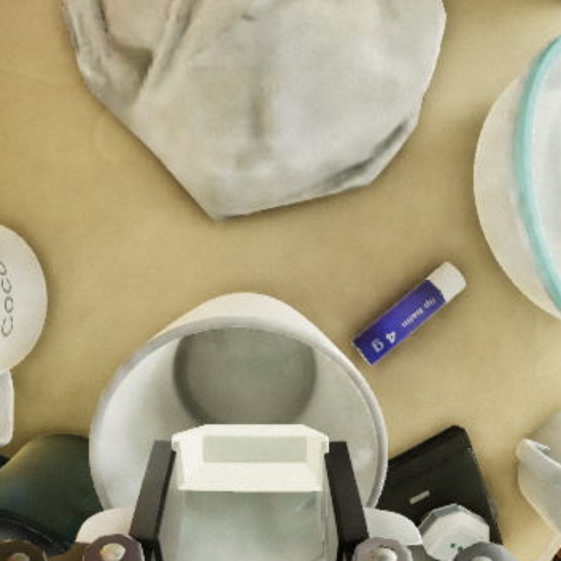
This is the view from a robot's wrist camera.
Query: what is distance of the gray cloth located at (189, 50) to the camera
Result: 18.8 cm
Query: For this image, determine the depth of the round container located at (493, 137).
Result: 19.2 cm
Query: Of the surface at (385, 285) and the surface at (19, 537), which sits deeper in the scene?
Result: the surface at (385, 285)
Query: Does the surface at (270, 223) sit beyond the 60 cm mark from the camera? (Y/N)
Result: N
